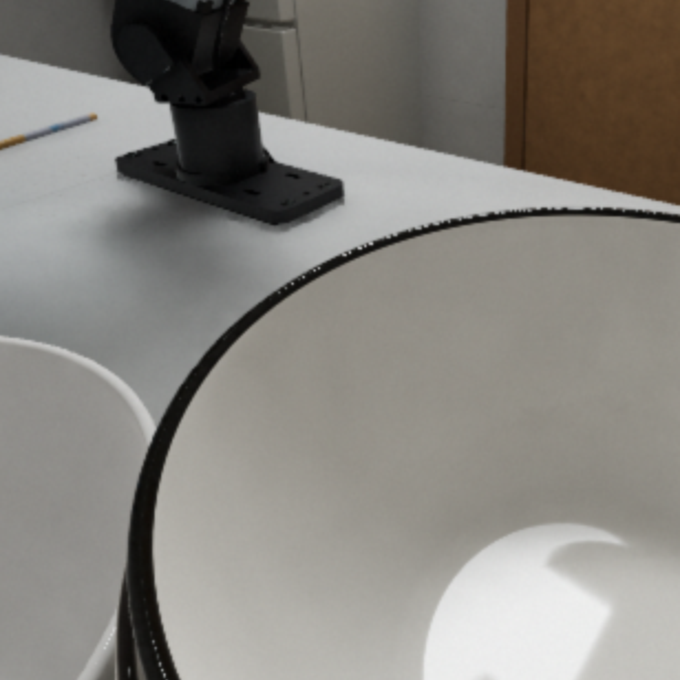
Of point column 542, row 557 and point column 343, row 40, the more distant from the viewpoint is point column 343, row 40.
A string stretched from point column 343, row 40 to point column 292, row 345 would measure two hundred twelve centimetres.
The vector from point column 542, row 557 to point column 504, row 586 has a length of one centimetre.
